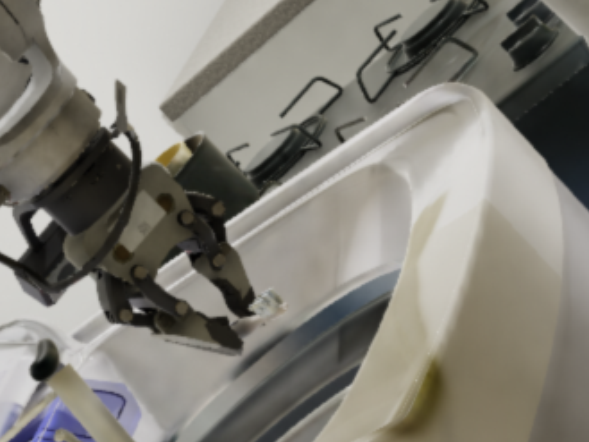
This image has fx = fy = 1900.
<question>Tell me how far into the scene the white toothbrush at pixel (x=267, y=305) sits, measured from the camera.</question>
<answer>about 1.1 m</answer>
<question>How far do you reckon the white toothbrush at pixel (x=267, y=305) is from the spot at (x=548, y=242)?</question>
<answer>about 0.2 m</answer>
<question>Out of the spot at (x=484, y=206) and the spot at (x=376, y=85), which one is the farther away?</question>
<answer>the spot at (x=376, y=85)</answer>
